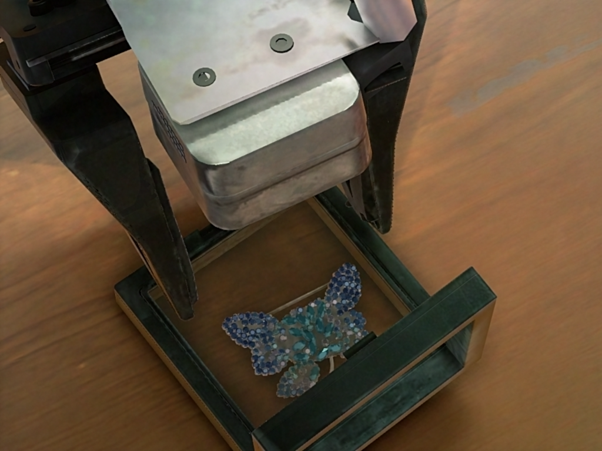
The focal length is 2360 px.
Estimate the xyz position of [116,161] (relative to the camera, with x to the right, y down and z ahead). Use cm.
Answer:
(-4.6, -1.6, 58.5)

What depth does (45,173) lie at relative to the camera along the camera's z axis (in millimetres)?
678

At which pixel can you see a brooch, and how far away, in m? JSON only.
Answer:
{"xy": [271, 349], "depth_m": 0.642}

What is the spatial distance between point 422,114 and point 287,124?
0.166 meters

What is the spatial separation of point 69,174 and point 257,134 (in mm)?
164

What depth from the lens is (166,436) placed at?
2.113 feet

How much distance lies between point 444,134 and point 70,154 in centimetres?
14.5

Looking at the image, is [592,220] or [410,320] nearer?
[410,320]

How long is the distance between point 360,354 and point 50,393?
0.114m

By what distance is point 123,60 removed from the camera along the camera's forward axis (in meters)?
0.693

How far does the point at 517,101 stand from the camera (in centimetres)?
68.8

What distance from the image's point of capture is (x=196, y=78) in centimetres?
53.0

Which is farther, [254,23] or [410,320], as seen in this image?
[410,320]

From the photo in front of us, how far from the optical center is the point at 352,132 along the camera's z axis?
532mm

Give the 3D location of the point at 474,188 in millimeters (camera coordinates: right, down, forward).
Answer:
(50, -11, 676)

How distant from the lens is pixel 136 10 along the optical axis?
547mm

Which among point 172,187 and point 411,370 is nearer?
point 411,370

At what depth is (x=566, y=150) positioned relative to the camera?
2.236 ft
